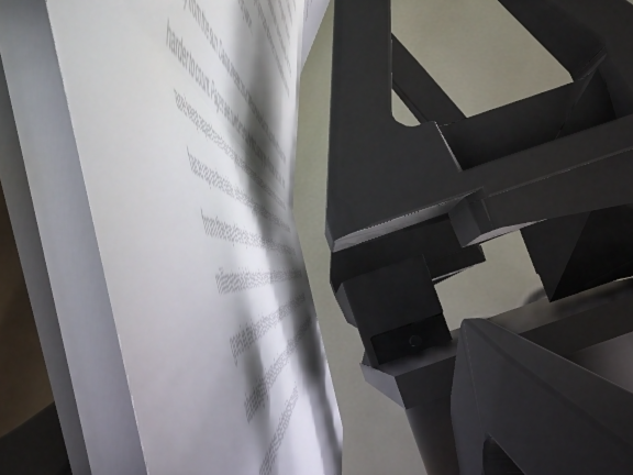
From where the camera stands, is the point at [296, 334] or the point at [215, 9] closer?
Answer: The point at [215, 9]
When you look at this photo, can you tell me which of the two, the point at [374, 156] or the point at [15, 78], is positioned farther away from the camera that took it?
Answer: The point at [374, 156]
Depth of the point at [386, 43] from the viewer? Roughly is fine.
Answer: Around 5 inches
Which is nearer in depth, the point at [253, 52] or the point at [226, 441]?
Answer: The point at [226, 441]
